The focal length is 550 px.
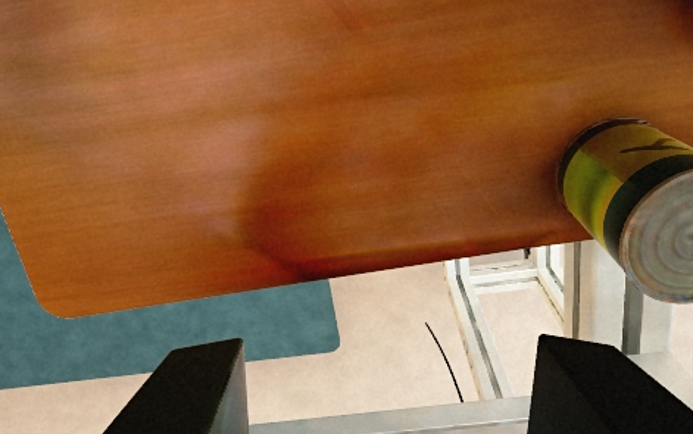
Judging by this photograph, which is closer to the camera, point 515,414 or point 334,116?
point 334,116

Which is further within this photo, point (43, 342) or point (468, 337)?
point (43, 342)

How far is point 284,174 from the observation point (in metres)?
0.21

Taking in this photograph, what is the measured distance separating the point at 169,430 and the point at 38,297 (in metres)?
0.20

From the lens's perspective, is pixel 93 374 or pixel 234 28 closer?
pixel 234 28

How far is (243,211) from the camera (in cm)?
21.7

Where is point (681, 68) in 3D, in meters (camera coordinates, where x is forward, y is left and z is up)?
(0.193, -0.118, 0.052)

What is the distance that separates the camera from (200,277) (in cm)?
22.9

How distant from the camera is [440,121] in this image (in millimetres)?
201

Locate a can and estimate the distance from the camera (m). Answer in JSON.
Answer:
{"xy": [674, 242], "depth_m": 0.156}

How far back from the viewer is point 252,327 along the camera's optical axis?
3.668ft

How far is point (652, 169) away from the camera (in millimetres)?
158

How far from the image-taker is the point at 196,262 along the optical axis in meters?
0.23

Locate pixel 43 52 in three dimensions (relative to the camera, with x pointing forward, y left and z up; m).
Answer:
(0.193, 0.108, 0.058)

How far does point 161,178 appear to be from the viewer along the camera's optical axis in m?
0.21

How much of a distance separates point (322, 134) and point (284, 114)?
16 mm

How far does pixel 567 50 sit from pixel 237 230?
0.14 meters
